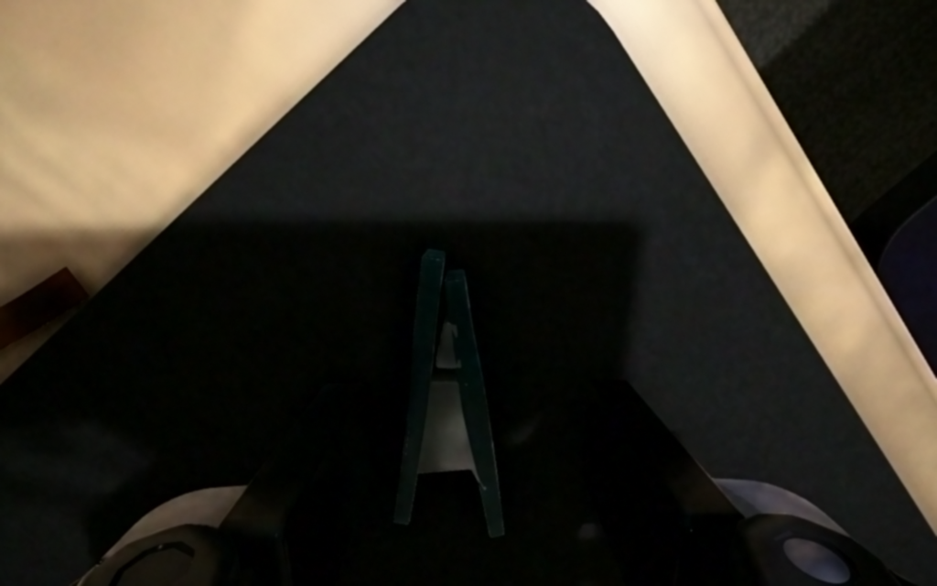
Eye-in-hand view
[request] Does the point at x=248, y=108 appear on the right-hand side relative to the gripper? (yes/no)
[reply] No
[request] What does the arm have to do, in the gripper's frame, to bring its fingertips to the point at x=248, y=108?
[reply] 1.7in to the left, then 2.3in up, then 0.4in forward
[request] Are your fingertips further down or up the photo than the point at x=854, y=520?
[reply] Up
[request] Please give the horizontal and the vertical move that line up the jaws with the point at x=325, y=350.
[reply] 1.2in to the left, then 0.5in up
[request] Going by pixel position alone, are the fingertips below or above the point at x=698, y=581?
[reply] Above
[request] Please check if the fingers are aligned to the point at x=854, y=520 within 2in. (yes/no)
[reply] No
